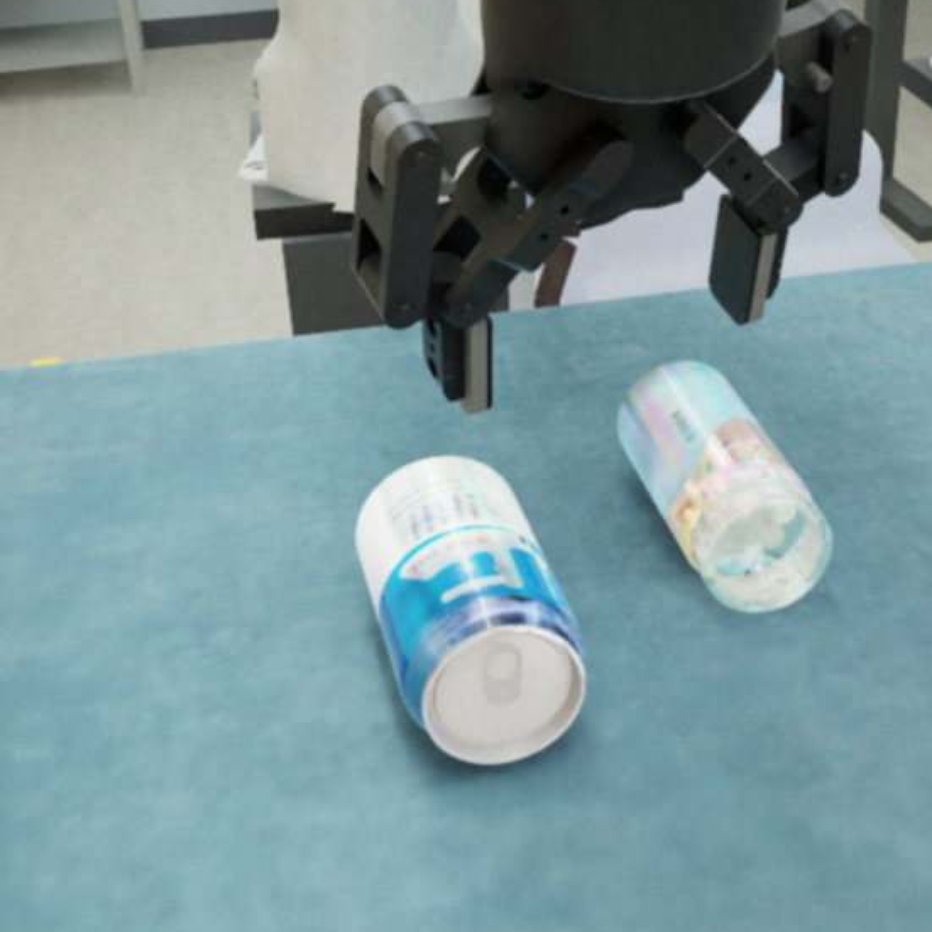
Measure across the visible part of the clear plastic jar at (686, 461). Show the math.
Real size ≈ 5.3 cm
Edge pixels: (647, 488), (754, 416)
Size in pixels = √((754 - 647)² + (488 - 416)²) = 129 px
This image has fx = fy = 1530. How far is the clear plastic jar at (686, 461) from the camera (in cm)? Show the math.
Depth = focal length × real size / size in pixels = 1530 × 5.3 / 129 = 62.9 cm
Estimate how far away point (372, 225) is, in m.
0.39
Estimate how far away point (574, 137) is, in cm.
38.7
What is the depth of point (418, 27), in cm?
91.7
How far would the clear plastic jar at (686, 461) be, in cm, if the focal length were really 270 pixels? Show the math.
Depth = focal length × real size / size in pixels = 270 × 5.3 / 129 = 11.1 cm
